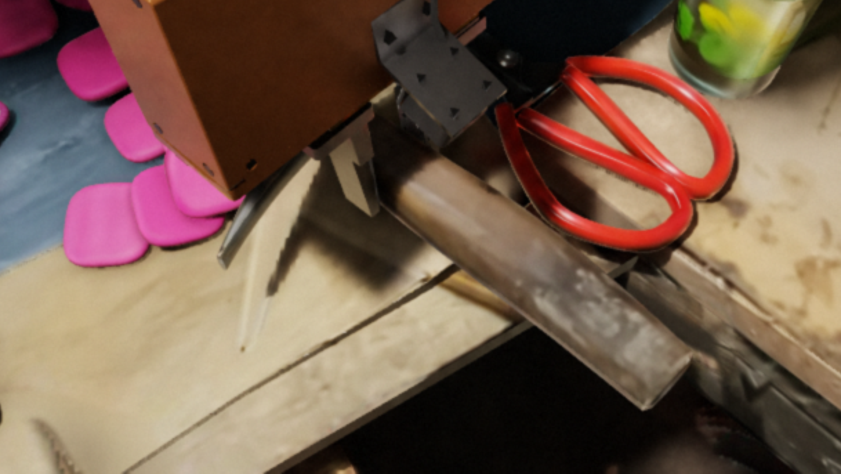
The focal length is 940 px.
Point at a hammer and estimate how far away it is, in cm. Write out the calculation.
Pixel: (499, 253)
Endpoints: (490, 291), (543, 222)
Size in the image = √((543 − 490)² + (291 − 222)²) = 87 px
True size ≈ 3.4 cm
Depth = focal length × true size / size in the image = 940 × 3.4 / 87 = 36.7 cm
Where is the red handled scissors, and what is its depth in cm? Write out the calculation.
Pixel: (642, 169)
Endpoints: (498, 131), (730, 174)
Size in the image = √((730 − 498)² + (174 − 131)²) = 236 px
True size ≈ 10.7 cm
Depth = focal length × true size / size in the image = 940 × 10.7 / 236 = 42.6 cm
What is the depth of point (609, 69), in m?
0.455
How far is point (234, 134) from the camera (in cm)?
27.6
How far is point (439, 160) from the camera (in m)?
0.380
